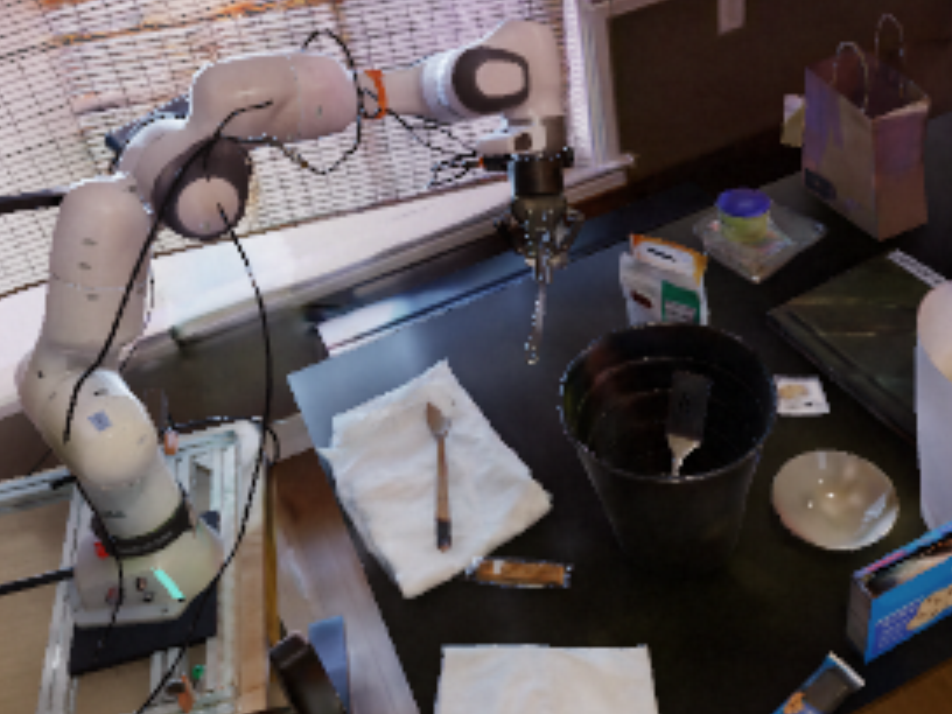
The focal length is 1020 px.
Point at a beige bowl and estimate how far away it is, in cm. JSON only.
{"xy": [866, 498], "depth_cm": 142.2}
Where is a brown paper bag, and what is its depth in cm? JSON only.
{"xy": [873, 113], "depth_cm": 190.2}
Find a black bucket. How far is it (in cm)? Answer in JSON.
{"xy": [617, 446], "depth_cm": 145.5}
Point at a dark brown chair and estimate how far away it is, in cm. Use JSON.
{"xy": [313, 701], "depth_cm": 107.0}
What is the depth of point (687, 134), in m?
2.64
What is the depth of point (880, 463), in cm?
149.3
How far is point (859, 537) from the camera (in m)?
1.39
